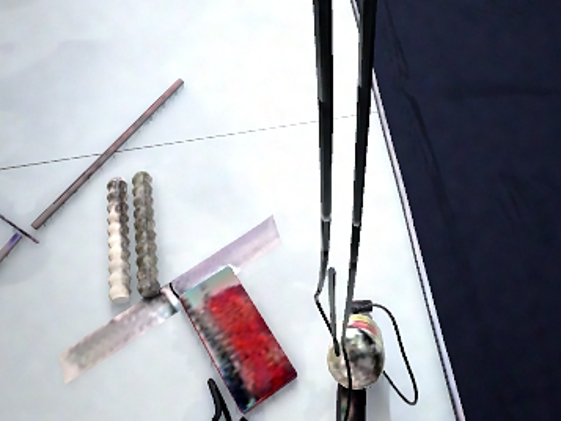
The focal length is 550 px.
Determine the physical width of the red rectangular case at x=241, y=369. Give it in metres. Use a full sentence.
The breadth of the red rectangular case at x=241, y=369 is about 0.099 m.

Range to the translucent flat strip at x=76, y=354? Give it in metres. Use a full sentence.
The camera sees the translucent flat strip at x=76, y=354 at a depth of 0.883 m.

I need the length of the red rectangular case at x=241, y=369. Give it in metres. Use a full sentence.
End to end, the red rectangular case at x=241, y=369 spans about 0.217 m.

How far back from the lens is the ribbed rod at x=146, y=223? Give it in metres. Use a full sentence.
Relative to the camera, the ribbed rod at x=146, y=223 sits at a depth of 0.976 m.

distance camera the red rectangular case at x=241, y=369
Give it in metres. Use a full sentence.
Relative to the camera, the red rectangular case at x=241, y=369 sits at a depth of 0.841 m.

